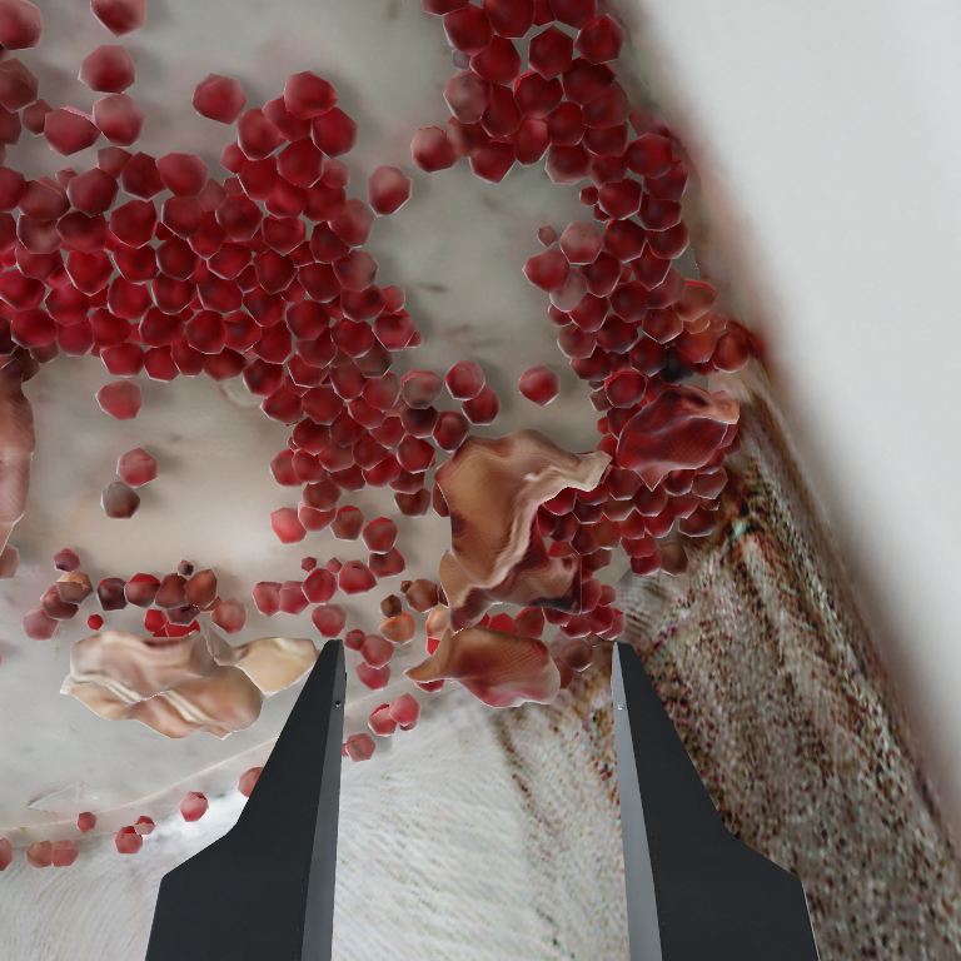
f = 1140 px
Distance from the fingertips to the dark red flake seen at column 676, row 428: 36mm.
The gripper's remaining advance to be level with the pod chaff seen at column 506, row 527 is 19mm.
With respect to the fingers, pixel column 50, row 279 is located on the left.
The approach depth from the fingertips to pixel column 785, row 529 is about 13mm.
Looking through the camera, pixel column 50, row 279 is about 121mm away.
